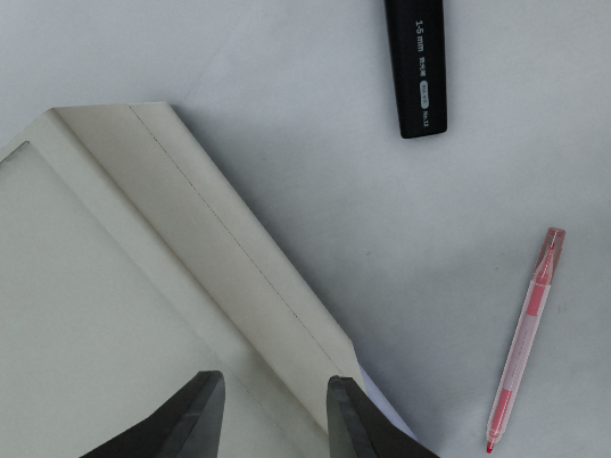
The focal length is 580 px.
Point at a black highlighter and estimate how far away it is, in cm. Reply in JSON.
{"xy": [424, 26], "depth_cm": 27.5}
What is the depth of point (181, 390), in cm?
12.9
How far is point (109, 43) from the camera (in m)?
0.29
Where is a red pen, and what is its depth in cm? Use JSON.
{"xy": [517, 361], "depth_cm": 34.4}
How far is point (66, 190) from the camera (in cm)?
15.6
